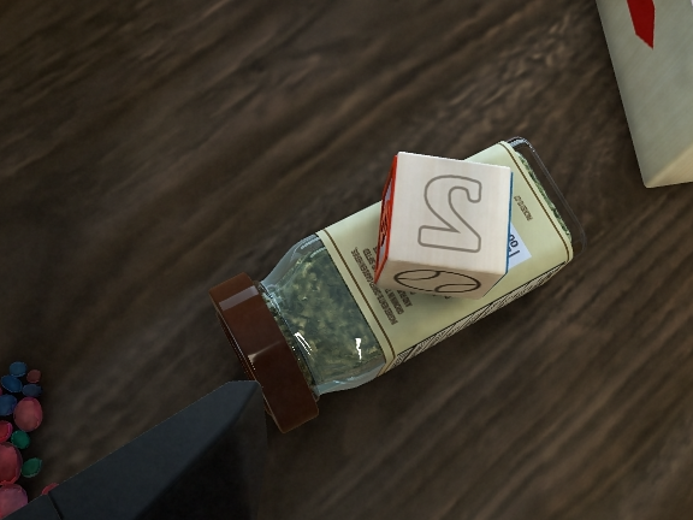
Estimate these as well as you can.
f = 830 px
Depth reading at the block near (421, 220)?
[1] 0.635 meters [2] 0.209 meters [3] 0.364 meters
2
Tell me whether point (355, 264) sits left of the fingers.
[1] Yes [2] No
1
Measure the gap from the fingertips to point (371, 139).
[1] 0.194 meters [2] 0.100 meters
1
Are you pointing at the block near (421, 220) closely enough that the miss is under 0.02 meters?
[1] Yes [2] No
1
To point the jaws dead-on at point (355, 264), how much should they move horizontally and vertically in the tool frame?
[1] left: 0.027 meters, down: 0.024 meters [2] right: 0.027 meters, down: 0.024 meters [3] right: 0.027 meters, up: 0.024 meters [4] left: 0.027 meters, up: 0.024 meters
1
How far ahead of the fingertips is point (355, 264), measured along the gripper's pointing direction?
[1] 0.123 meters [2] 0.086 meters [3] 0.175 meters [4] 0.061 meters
1
